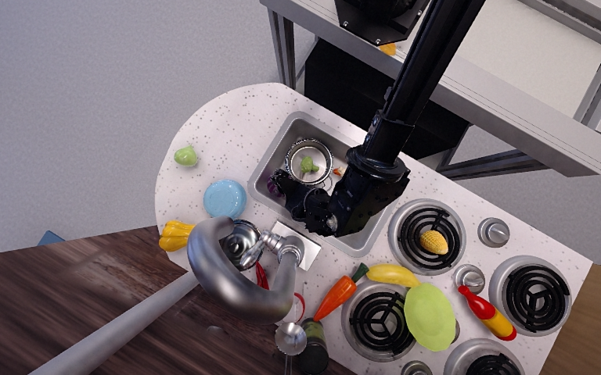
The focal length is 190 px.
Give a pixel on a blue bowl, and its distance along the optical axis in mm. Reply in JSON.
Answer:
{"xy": [221, 192], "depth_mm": 337}

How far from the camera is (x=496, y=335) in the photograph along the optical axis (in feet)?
1.063

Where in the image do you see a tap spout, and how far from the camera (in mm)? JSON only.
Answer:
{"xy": [248, 304], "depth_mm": 122}

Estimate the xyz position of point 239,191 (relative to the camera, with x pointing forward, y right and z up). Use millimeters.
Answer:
(344, -108, -6)

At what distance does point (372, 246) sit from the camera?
354 mm

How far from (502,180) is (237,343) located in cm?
125.7

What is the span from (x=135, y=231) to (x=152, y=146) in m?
0.732

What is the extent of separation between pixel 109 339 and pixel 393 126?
0.931 feet

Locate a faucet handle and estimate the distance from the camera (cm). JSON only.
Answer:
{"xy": [251, 256], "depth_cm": 28.0}

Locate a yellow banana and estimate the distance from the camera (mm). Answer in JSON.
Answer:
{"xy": [383, 269], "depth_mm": 329}

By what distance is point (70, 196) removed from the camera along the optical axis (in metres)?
0.917

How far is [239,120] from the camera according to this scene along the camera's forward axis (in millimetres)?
372

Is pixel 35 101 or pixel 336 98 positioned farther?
pixel 35 101

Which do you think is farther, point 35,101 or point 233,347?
point 35,101

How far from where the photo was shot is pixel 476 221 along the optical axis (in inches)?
14.14

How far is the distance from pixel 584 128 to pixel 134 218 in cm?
141.3

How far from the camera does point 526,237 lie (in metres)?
0.357

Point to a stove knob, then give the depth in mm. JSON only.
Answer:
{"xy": [500, 231], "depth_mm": 337}

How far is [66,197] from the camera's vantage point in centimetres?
91.7

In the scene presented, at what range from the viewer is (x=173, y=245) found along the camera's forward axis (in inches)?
12.34

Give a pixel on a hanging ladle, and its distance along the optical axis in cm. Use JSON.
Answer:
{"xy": [288, 344], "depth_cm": 27.9}

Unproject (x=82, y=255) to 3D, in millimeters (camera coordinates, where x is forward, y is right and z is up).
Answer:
(266, -298, -93)

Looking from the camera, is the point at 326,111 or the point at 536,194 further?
the point at 536,194
